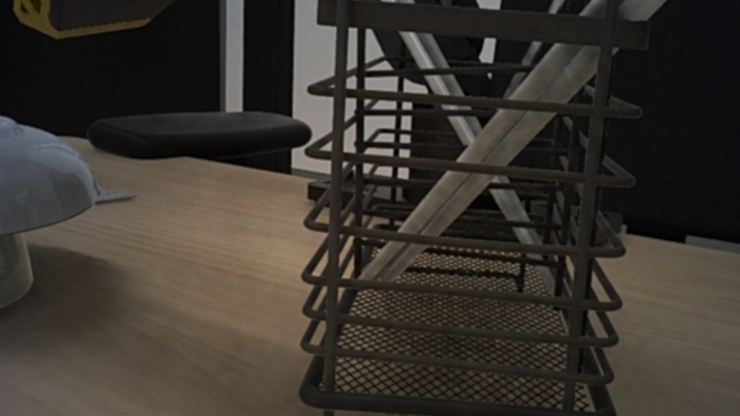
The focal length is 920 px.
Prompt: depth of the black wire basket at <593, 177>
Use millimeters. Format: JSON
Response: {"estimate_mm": 216}

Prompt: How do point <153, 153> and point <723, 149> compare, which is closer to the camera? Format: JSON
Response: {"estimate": "point <153, 153>"}

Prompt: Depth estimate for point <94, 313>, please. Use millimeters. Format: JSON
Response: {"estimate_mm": 384}

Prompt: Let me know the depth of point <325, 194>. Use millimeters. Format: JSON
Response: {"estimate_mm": 260}

